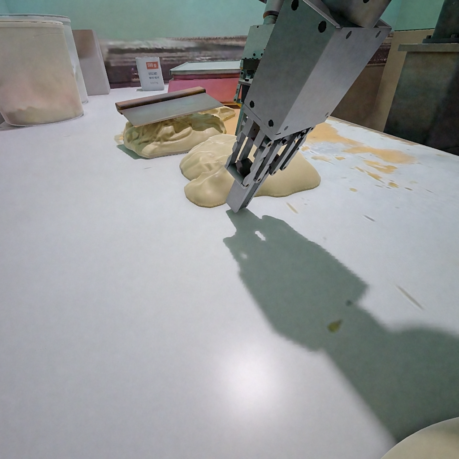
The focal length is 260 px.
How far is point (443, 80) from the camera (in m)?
0.59
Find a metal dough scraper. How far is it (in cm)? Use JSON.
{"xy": [136, 109], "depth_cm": 54.1}
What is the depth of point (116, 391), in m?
0.17
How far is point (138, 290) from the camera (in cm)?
23.6
